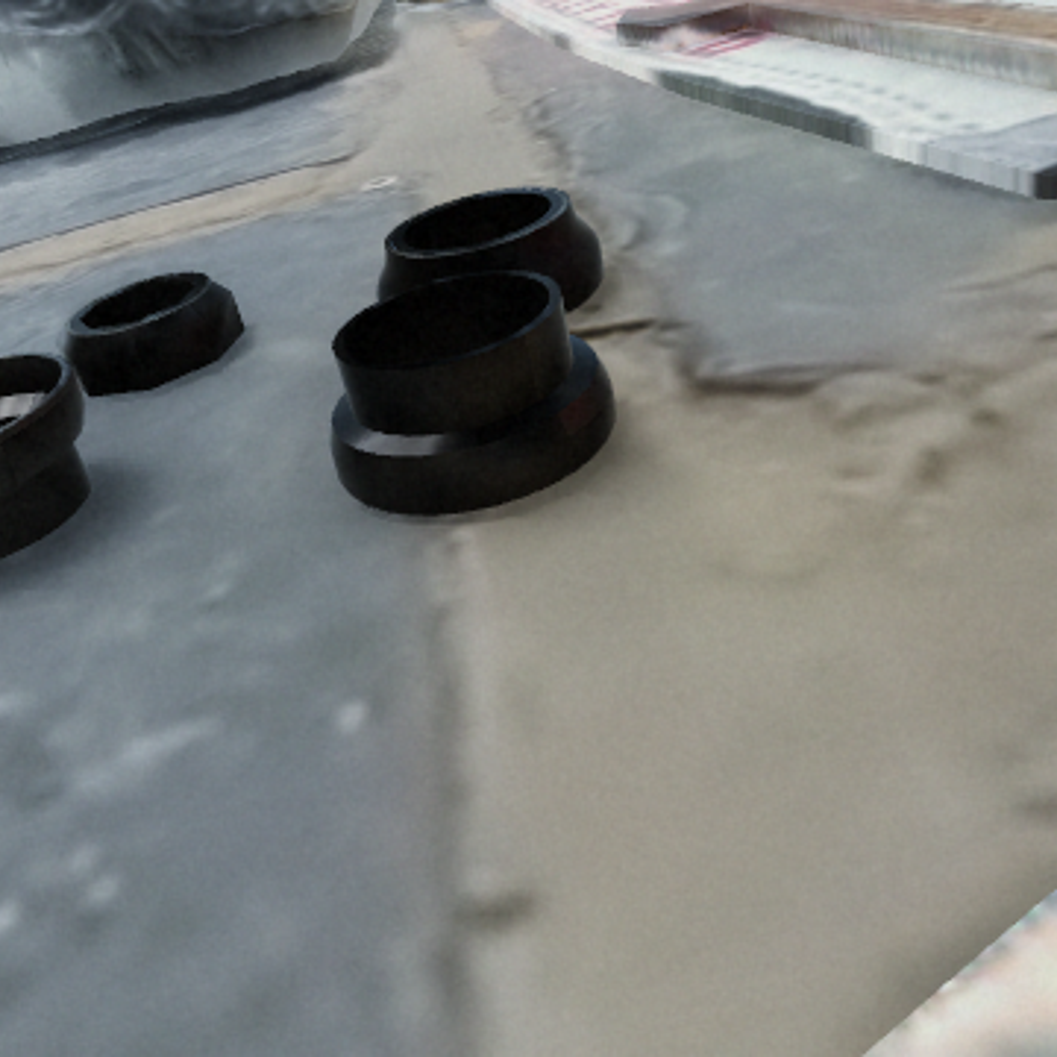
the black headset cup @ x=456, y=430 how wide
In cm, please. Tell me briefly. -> The physical width of the black headset cup @ x=456, y=430 comes out to 3.6 cm.
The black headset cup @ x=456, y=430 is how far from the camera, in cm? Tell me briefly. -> From where the picture was taken, the black headset cup @ x=456, y=430 is about 13.8 cm away.
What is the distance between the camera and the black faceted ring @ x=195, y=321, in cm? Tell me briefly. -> The distance from the camera to the black faceted ring @ x=195, y=321 is 20.4 cm.
